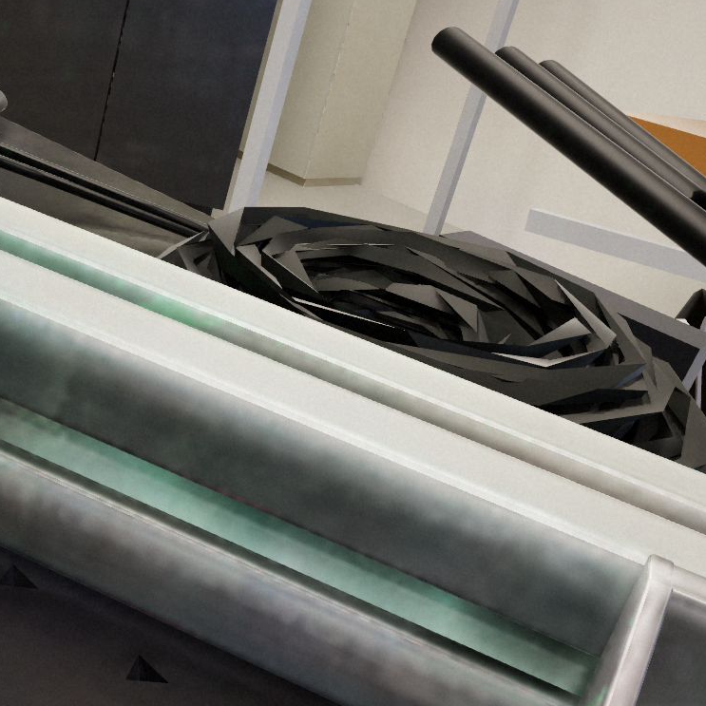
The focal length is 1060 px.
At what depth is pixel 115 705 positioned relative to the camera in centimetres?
13.6

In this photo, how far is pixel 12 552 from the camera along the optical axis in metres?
0.16

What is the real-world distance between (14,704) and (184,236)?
0.795 feet

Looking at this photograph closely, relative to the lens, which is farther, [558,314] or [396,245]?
[396,245]

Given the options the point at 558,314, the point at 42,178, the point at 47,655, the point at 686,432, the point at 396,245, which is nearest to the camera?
the point at 47,655

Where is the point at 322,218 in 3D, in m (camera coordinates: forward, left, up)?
(0.312, 0.009, 0.040)

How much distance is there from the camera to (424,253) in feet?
1.02

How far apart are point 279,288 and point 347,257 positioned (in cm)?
6.5

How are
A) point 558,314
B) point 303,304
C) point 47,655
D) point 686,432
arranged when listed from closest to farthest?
point 47,655 < point 303,304 < point 686,432 < point 558,314

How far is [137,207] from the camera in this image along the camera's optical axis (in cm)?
35.2

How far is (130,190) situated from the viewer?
0.40 metres

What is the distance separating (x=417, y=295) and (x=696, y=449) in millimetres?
90

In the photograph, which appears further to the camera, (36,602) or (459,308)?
(459,308)

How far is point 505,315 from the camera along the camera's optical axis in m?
0.29

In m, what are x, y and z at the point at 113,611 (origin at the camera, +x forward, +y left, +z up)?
(0.153, 0.035, -0.038)

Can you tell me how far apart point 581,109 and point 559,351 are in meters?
0.14

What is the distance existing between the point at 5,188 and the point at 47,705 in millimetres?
260

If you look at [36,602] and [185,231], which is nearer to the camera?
[36,602]

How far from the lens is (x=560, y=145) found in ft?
1.18

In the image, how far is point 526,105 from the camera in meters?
0.37

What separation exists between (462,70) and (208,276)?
171 millimetres

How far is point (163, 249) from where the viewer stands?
0.35 m

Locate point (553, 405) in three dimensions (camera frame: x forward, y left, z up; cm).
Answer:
(23.7, -4.5, -1.2)
